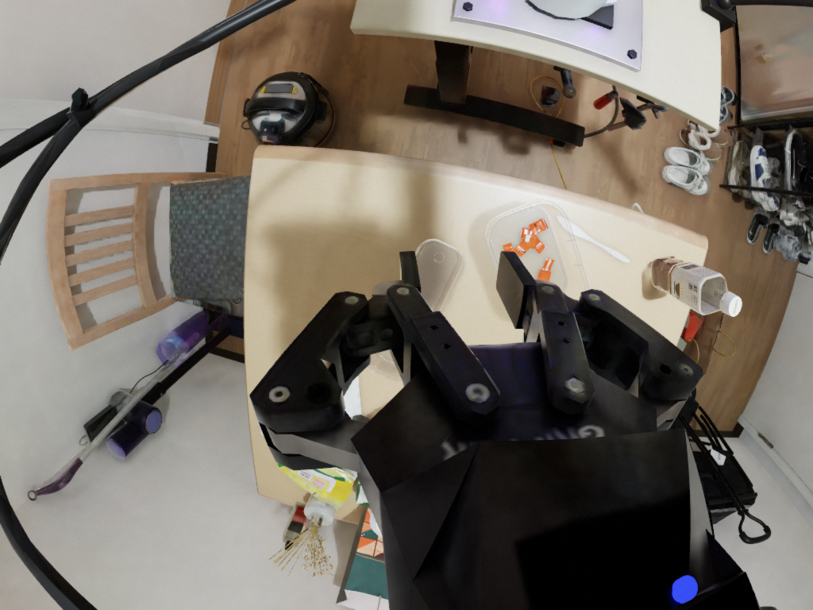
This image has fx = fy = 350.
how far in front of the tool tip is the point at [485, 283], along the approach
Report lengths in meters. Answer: 0.359 m along the approach axis.
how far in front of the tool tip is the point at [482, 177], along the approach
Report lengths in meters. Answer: 0.405 m along the approach axis.
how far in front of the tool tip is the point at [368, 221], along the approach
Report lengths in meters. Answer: 0.415 m along the approach axis.
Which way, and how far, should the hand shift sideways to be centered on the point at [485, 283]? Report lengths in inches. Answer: Just about 4.9 in to the right.
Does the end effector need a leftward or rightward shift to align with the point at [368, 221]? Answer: Left.
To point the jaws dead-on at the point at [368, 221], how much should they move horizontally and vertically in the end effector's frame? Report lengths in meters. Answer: You'd move 0.071 m to the left and 0.111 m down.
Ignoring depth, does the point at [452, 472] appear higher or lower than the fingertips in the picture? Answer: In the picture, the point at [452, 472] appears lower than the fingertips.
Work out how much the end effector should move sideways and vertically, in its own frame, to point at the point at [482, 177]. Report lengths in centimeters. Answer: In the gripper's own frame, pointing the fingers straight at the point at [482, 177] calls for a shift of 11.6 cm to the right and 3.1 cm down.
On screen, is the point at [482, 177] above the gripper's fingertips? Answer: Yes.
